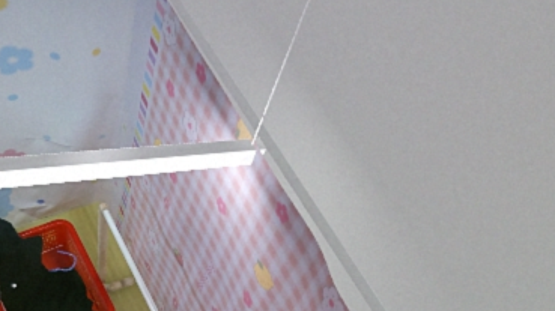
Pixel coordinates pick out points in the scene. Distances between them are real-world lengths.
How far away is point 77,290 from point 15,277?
169mm

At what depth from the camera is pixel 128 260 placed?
1.41 meters

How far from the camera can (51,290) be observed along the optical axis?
172.8 cm

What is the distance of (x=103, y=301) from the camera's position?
169.1 centimetres

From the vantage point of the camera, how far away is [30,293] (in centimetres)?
168.5

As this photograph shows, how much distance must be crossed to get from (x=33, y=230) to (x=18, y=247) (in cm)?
6.7

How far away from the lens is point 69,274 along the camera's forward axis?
179.1cm

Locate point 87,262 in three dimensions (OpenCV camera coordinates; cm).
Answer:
(-53.3, 29.9, 173.9)

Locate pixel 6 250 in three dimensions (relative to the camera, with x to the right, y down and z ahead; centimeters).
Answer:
(-73.6, 25.7, 169.4)

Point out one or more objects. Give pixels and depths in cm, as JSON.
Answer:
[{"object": "red plastic basket", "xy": [92, 277], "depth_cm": 171.7}, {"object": "drying rack", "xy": [104, 241], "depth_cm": 158.1}]

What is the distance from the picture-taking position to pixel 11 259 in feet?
5.57

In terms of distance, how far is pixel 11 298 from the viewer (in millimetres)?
1668

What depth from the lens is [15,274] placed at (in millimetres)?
1689
